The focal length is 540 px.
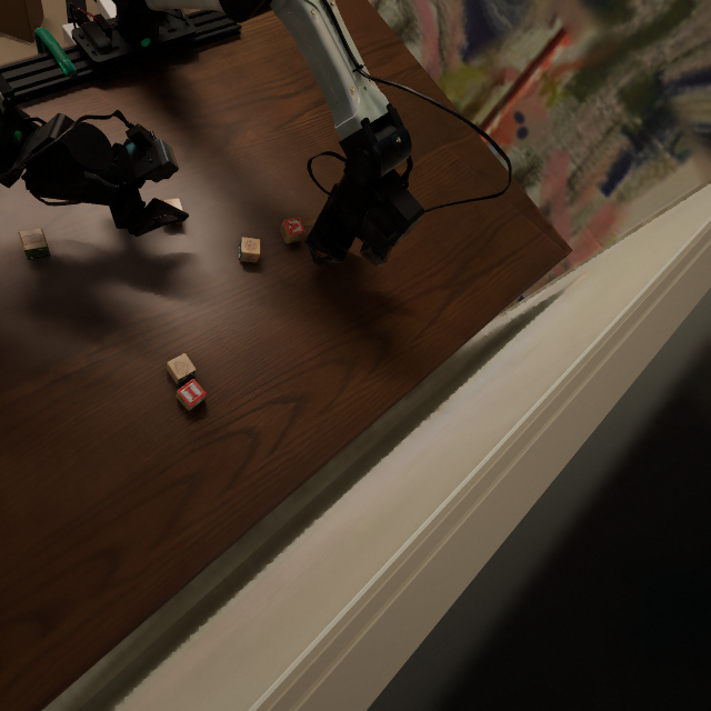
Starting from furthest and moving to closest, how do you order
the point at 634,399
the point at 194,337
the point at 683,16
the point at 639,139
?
1. the point at 639,139
2. the point at 683,16
3. the point at 194,337
4. the point at 634,399

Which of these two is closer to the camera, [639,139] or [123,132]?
[123,132]

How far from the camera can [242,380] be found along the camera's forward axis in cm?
82.7

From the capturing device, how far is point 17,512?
26.40 inches

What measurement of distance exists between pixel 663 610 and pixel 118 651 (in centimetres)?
118.3

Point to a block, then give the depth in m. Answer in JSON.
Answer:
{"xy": [181, 362], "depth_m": 0.772}

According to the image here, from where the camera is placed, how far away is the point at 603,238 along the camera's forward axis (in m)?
1.375

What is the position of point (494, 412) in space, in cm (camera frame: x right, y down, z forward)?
(17.6, 7.2, 67.5)

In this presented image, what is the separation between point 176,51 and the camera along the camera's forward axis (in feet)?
3.181

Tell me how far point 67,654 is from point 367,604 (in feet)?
1.455

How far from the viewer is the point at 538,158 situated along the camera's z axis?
1.376 m

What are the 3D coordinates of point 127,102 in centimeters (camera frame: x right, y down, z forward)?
(-38.7, -42.9, 90.9)

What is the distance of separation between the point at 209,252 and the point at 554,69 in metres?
0.916

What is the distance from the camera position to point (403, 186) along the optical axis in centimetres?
74.9

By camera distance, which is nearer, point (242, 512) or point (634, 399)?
point (634, 399)

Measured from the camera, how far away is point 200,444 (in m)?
0.775

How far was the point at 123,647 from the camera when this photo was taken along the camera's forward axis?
113.3 cm

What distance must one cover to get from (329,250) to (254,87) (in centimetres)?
41.3
